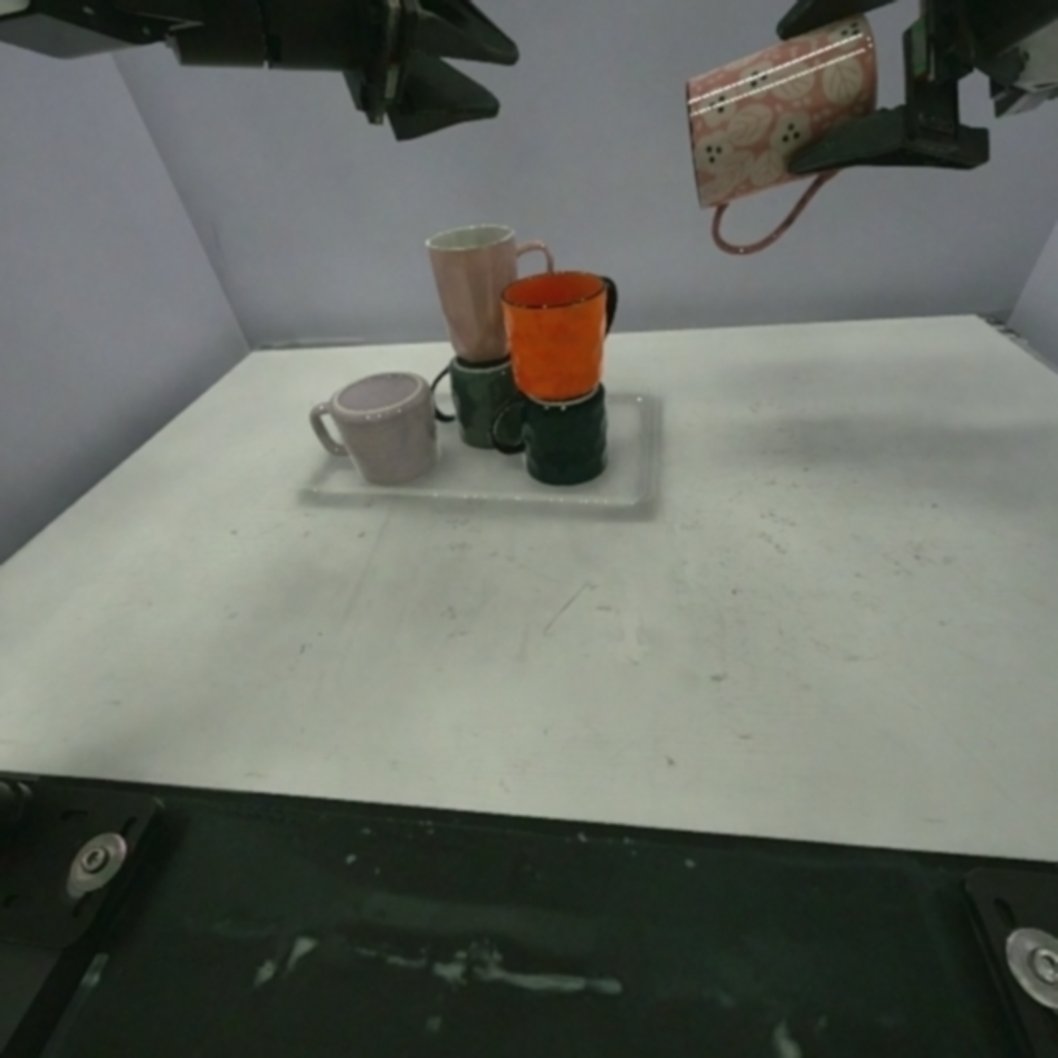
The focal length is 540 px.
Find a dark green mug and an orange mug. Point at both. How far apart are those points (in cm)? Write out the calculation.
Dark green mug: at (551, 440), depth ≈ 50.6 cm
Orange mug: at (571, 344), depth ≈ 45.0 cm
Offset across the image ≈ 7.3 cm
Depth offset = 50.6 - 45.0 = 5.6 cm
Total distance = √(offset across the image² + depth offset²) = √(7.3² + 5.6²) = 9.2 cm
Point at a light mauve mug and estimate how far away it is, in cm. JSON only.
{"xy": [389, 409], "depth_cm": 51.3}
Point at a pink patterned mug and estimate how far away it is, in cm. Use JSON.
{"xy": [827, 98], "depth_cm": 35.9}
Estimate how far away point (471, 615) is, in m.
0.427
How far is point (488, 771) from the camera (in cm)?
33.2
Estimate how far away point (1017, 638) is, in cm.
36.4
